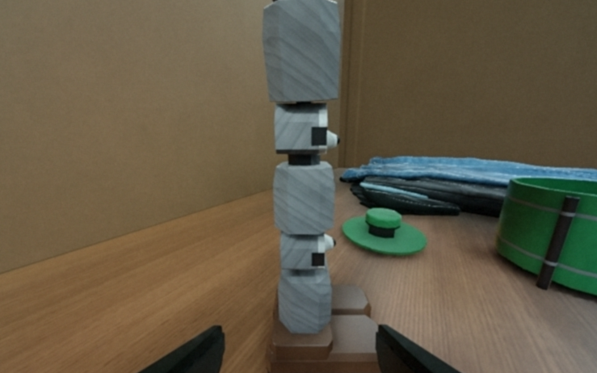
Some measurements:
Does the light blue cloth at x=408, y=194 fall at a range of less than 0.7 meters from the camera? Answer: yes
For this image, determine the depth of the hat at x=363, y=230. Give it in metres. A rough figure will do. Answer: About 0.23 meters.
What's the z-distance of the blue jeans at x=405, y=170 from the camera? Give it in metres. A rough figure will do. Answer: I'd estimate 0.41 meters.
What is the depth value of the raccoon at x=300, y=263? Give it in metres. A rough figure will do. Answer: Around 0.08 meters.
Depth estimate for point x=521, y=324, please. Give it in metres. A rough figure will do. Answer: That's 0.11 meters.
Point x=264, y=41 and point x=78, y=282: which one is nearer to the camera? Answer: Point x=264, y=41 is nearer the lens.
